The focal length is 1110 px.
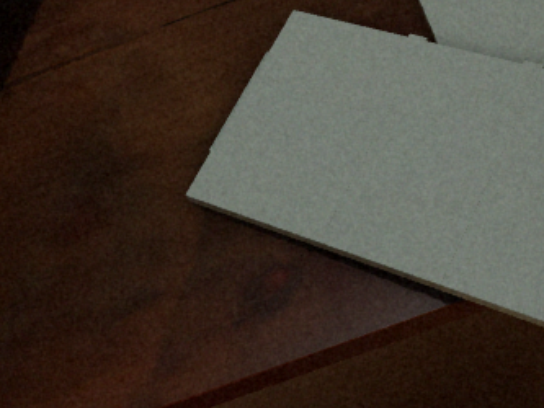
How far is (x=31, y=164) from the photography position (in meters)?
0.817

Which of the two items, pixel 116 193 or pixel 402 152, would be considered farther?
pixel 116 193

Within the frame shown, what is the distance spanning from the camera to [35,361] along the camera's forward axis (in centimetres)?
73.2

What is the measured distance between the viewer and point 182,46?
83.8cm

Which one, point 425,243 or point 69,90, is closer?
point 425,243

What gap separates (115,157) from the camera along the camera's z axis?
2.626 ft

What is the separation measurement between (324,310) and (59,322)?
18.0cm

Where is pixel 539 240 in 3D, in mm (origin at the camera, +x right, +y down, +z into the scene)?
(159, 22, 660)

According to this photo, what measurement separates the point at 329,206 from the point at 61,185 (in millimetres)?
208

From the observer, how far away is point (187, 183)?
2.535ft

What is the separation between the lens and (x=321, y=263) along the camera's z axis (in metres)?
0.714

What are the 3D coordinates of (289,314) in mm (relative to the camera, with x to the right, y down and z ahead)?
(11, 69, 702)

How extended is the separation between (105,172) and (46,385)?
0.161 m

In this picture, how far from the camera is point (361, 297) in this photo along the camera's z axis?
2.280 ft

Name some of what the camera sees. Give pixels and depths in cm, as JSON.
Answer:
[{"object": "white panel", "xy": [423, 154], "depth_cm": 71.4}]

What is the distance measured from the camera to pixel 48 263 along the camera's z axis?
76.9cm

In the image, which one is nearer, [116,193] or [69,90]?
[116,193]

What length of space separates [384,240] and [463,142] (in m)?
0.083
